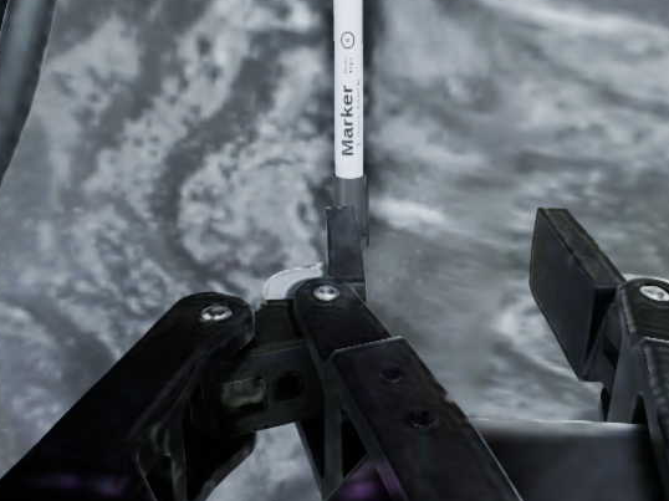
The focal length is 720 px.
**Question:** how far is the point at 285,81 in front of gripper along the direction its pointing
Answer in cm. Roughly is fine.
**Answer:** about 12 centimetres

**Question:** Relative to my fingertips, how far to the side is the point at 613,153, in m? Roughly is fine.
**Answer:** 0.09 metres right

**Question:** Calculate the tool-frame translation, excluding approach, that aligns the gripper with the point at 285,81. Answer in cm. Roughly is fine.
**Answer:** 4 centimetres left; 1 centimetre up

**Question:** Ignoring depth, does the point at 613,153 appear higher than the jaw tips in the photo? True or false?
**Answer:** true

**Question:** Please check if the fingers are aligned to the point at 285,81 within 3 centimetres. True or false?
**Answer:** false

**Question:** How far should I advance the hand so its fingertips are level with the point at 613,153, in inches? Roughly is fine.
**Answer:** about 5 inches

